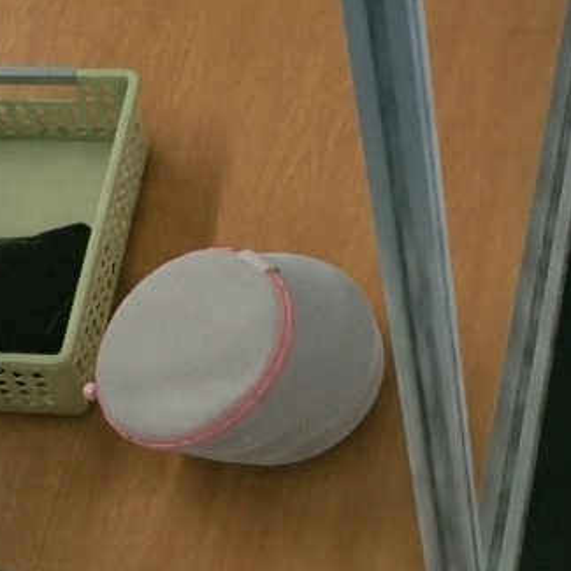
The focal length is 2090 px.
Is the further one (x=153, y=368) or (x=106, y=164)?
(x=106, y=164)

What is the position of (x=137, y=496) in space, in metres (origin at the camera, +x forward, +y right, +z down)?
(1.544, -0.109, 0.156)

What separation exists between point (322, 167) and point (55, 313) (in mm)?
258

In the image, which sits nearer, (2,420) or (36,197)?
(2,420)

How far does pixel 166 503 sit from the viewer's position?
153.7 cm

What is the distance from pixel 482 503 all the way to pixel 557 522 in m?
0.871

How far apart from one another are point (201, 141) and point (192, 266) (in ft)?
0.868

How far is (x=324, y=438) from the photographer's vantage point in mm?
1514

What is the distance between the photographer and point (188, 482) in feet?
5.070

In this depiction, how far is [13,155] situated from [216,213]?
193mm

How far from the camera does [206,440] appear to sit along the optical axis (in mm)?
1455

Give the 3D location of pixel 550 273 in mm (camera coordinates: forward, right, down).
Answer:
(1632, 206, -9)

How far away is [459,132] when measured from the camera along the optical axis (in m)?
1.722

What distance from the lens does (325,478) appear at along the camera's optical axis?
1.532m

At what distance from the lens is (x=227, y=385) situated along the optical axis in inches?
57.18

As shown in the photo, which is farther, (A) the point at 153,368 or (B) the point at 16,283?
(B) the point at 16,283

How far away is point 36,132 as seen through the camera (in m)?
1.766
